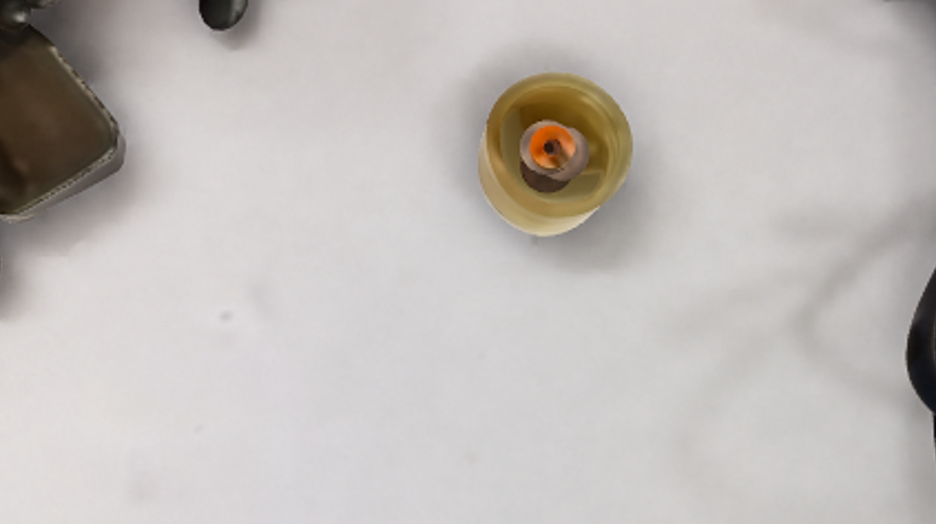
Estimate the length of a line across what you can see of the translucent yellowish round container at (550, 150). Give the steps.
Real span ~ 3.4 cm
Opposite edges: (493, 208), (608, 94)
Apparent span = sqrt((608 - 493)**2 + (208 - 94)**2) = 162 px
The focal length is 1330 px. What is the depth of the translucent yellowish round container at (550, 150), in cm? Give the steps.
Depth = focal length * real span / apparent span = 1330 * 3.4 / 162 = 27.9 cm
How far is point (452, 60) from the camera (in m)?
0.291
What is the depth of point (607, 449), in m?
0.283
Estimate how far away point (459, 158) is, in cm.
28.9
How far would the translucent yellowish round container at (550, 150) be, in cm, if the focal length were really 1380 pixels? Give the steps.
Depth = focal length * real span / apparent span = 1380 * 3.4 / 162 = 29.0 cm
